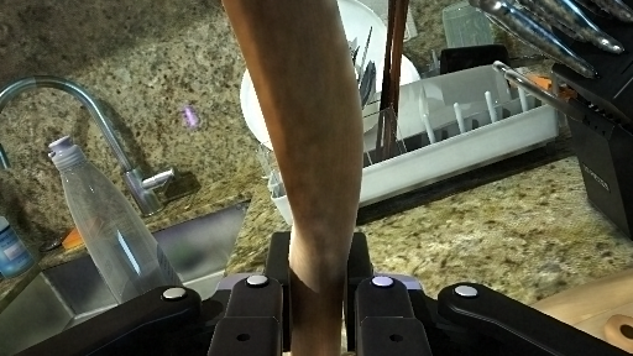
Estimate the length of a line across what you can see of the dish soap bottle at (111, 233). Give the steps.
Actual size ≈ 6.2 cm
Endpoints: (87, 248), (140, 217)
Apparent size = √((140 − 87)² + (248 − 217)²) = 61 px
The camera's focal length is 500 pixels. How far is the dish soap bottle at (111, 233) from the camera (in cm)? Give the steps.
Depth = focal length × actual size / apparent size = 500 × 6.2 / 61 = 50.8 cm
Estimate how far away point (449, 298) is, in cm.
11.0
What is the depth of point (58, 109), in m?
1.08
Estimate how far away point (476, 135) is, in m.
0.61
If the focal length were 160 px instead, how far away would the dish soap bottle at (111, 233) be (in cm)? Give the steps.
Depth = focal length × actual size / apparent size = 160 × 6.2 / 61 = 16.3 cm
